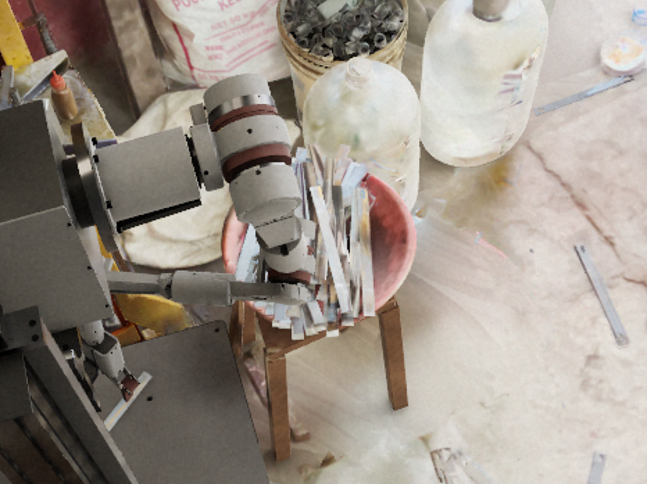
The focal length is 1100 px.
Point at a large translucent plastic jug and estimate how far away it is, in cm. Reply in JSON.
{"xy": [460, 108], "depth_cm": 257.8}
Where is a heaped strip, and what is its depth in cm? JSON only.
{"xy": [346, 175], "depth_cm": 216.0}
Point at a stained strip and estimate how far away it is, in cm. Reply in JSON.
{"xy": [361, 196], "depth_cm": 212.2}
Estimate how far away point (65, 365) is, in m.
1.374
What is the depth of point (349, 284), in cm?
204.4
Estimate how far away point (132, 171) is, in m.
1.336
